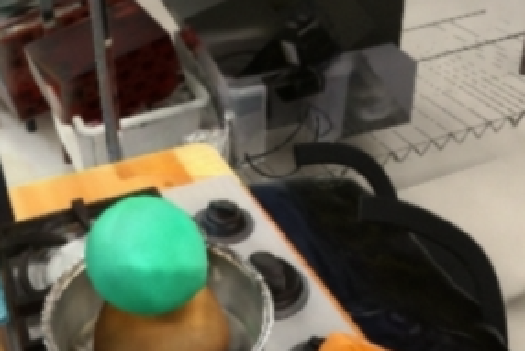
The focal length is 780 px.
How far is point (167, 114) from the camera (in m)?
1.411
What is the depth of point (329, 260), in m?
1.190
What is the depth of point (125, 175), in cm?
71.3
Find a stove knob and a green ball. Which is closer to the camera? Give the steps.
Stove knob: pixel (228, 221), depth ≈ 60.1 cm
Green ball: pixel (131, 272), depth ≈ 38.0 cm
Comparison: 38.0 < 60.1
Answer: green ball
